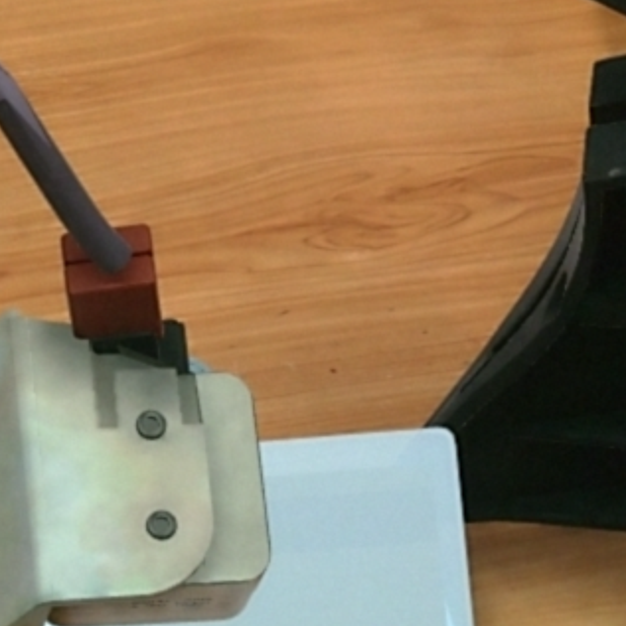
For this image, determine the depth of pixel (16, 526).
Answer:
83.2 cm
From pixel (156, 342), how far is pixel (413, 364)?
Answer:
29.8 cm
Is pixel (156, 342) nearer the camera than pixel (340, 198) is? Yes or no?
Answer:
Yes
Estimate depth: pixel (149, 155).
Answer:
120.6 cm
